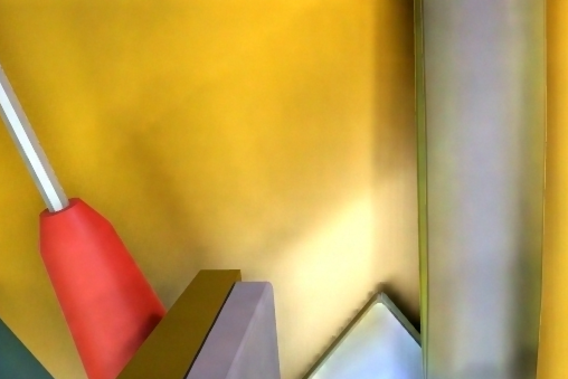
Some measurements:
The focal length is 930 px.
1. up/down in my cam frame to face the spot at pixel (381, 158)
In the picture, up.
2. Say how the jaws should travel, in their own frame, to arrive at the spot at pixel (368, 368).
About 0.7 cm left, 1.1 cm down and 1.5 cm forward.
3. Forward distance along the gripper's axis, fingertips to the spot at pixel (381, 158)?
It's 1.8 cm.
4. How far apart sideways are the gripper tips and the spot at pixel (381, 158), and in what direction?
Maybe 0.6 cm left.
